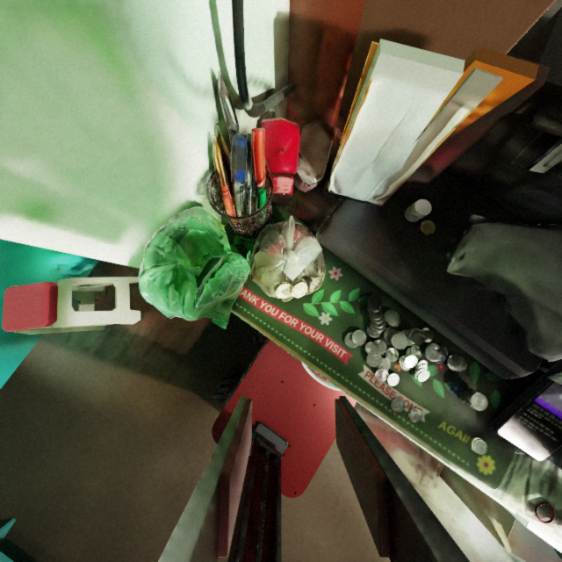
TCP delta to the green plastic bag near (183, 284) (centimeters; use signs: + is left and down and forward) ... [11.6, -8.4, 8.3]
the green mat near (339, 313) horizontal offset from tool tip (centimeters; positive means left) ... -9.0
required vertical TCP shift to the red marker near (257, 159), wrist frame (centimeters; count down as positive) ... -21.6
the green mat near (339, 313) approach-axis distance ahead of gripper (centimeters) ... 17.9
